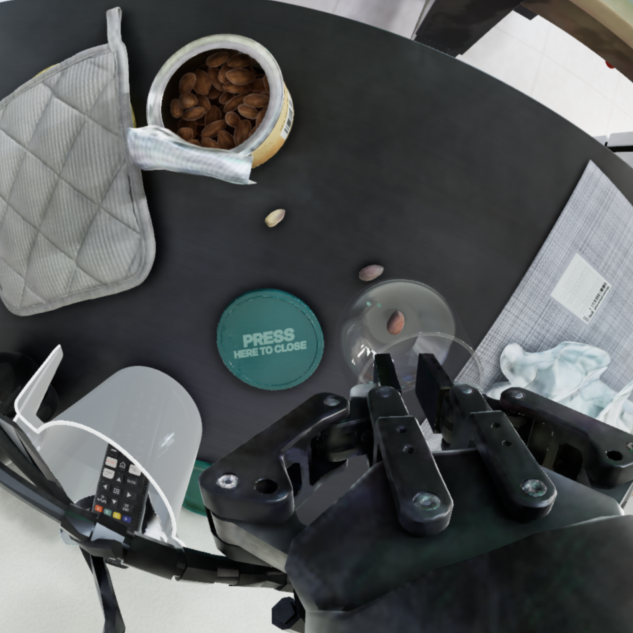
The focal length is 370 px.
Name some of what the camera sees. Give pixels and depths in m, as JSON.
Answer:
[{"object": "green round lid", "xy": [266, 324], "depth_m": 0.285}, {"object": "gray quilted oven mat", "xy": [52, 224], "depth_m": 0.248}, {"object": "open can", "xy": [236, 167], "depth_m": 0.185}]

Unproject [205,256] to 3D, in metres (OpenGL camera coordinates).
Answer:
(-0.087, 0.046, -0.275)

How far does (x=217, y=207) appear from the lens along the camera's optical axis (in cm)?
26.2

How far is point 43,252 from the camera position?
25.6 cm

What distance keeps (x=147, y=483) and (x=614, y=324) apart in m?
0.452

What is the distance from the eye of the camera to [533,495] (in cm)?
6.3

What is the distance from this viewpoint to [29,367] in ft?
0.964

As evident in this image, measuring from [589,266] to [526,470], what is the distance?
28.2cm

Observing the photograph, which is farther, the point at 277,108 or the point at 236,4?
the point at 236,4

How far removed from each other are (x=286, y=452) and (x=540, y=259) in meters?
0.269

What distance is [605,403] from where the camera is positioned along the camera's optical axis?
0.966 feet

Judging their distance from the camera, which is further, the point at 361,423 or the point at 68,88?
the point at 68,88

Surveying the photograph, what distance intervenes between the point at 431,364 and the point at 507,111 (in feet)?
0.713

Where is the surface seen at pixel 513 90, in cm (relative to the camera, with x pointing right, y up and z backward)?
(15.0, 17.8, -21.8)

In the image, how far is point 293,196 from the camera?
0.257 m

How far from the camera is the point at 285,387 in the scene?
0.995ft

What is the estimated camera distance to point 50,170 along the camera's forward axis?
0.771 feet

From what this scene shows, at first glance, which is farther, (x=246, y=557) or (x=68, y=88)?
(x=68, y=88)
